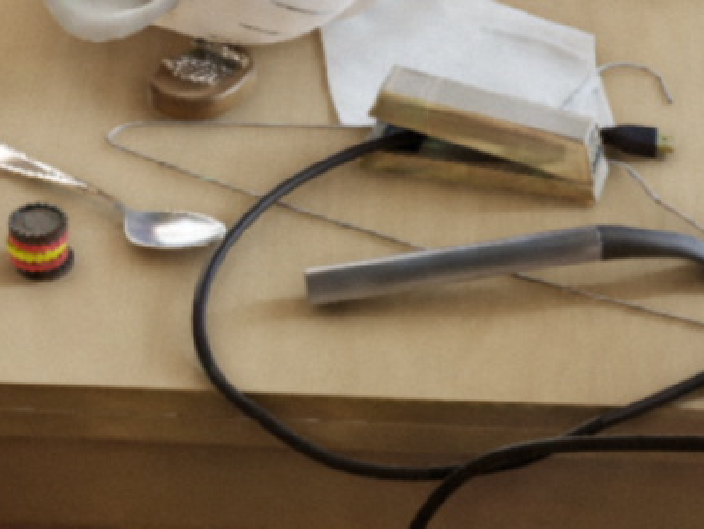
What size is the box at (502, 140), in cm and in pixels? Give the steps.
Real span ≈ 13.7 cm
Endpoints: (368, 113), (605, 161)
Apparent span = √((605 − 368)² + (161 − 113)²) = 242 px
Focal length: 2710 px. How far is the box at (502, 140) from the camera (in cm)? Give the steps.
Distance = focal length × real span / apparent span = 2710 × 13.7 / 242 = 153.4 cm
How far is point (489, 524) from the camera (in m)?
1.436
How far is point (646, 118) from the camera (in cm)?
160.0
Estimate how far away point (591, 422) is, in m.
1.351
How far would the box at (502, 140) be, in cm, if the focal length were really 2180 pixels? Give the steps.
Distance = focal length × real span / apparent span = 2180 × 13.7 / 242 = 123.4 cm
